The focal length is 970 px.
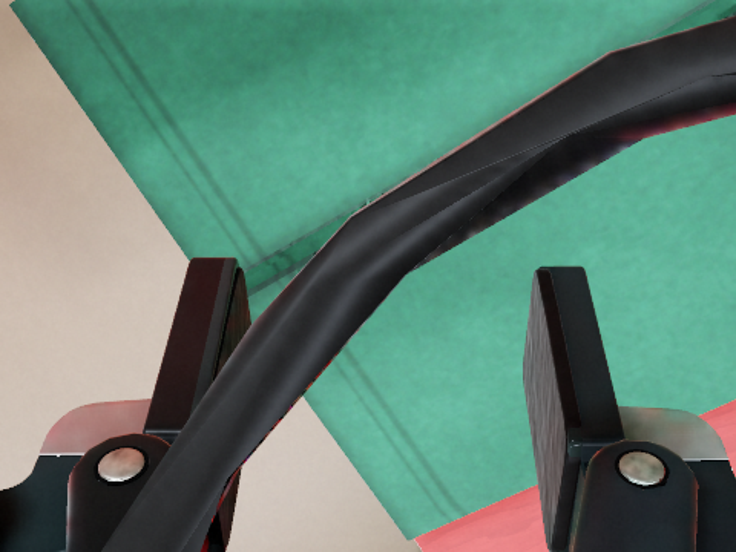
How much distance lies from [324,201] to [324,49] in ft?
0.119

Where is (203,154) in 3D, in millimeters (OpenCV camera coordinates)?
(-40, -30, 239)

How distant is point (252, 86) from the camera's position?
230mm

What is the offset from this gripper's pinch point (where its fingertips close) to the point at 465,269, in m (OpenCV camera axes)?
(0.021, -0.007, 0.087)

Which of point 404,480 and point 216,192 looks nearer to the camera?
point 216,192

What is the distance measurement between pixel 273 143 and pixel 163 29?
0.036 metres

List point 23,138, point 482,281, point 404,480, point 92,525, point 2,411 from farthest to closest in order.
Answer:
point 2,411, point 23,138, point 404,480, point 482,281, point 92,525

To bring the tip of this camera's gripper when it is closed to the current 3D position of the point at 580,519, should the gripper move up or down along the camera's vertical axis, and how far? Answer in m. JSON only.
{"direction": "down", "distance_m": 0.020}

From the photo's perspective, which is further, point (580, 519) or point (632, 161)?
point (632, 161)

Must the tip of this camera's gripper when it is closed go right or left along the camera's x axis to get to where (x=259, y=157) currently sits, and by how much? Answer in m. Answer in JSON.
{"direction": "left", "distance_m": 0.029}

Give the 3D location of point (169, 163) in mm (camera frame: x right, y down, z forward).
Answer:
(-49, -28, 241)

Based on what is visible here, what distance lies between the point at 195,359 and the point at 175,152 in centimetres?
12.7

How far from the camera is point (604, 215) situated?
22.5 cm

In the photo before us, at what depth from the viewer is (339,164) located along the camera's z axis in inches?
9.16

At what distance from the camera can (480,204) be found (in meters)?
0.057

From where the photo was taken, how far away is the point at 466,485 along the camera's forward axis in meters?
0.260

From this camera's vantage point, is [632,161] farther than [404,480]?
No

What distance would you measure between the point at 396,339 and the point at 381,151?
0.049 metres

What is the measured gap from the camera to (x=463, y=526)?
0.276 meters

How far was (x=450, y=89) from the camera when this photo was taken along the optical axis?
221 mm

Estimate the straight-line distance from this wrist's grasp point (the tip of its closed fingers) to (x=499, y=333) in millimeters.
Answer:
97

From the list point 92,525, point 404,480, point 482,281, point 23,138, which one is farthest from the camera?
point 23,138

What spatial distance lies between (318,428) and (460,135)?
167 mm

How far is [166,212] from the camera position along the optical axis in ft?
0.809

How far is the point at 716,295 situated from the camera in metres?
0.227

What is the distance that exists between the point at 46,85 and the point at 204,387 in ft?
0.793

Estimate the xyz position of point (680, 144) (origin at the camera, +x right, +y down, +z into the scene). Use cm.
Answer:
(7.0, -2.9, 21.5)
